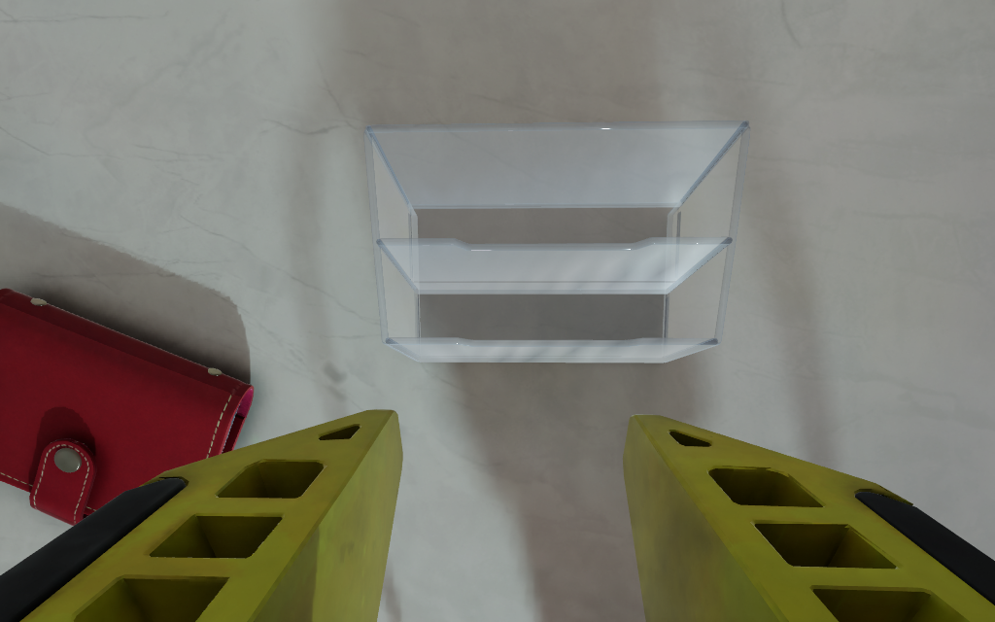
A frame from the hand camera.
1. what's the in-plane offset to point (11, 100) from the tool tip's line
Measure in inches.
8 inches left and 1 inch up, roughly.
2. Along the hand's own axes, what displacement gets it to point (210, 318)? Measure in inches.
Measured from the fingertips in the end effector's frame, point (210, 318) lies 5 inches left, 2 inches down and 4 inches forward.
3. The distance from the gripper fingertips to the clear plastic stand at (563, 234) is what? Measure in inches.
The fingertips are 4 inches from the clear plastic stand.
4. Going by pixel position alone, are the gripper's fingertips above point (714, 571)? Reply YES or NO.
YES.
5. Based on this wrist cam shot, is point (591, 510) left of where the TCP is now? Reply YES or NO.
NO.
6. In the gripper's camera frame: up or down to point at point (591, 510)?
Move the hand down.
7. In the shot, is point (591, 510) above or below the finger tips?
In the shot, point (591, 510) is below the finger tips.
